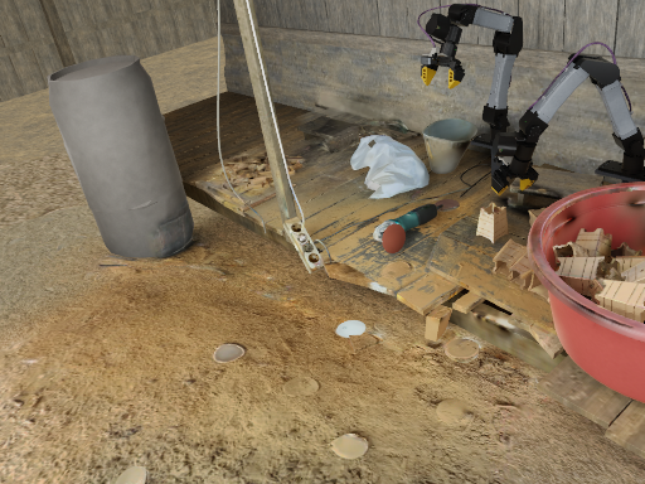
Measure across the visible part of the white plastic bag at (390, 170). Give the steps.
True span ≈ 27.1 cm
Edges: (378, 135), (398, 193)
Span in pixels = sqrt((398 - 378)^2 + (193 - 135)^2) = 61 px
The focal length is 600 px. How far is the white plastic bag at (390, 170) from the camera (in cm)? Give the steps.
Depth = focal length * true span / span in pixels = 600 * 27.1 / 61 = 266.6 cm
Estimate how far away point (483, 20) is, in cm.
205.6
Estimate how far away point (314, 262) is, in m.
2.195
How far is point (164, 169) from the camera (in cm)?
263.0
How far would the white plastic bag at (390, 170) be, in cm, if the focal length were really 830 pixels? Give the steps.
Depth = focal length * true span / span in pixels = 830 * 27.1 / 61 = 368.7 cm
